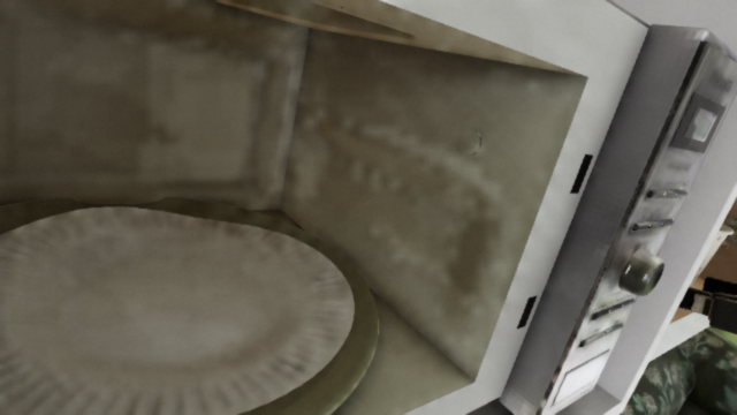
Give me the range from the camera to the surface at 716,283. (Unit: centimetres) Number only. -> 48
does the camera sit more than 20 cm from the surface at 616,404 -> yes
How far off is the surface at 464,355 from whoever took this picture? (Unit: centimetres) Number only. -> 28
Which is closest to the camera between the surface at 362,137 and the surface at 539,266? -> surface at 539,266
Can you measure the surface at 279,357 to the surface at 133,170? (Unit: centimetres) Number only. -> 27
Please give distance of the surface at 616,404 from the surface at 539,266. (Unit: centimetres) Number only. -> 19
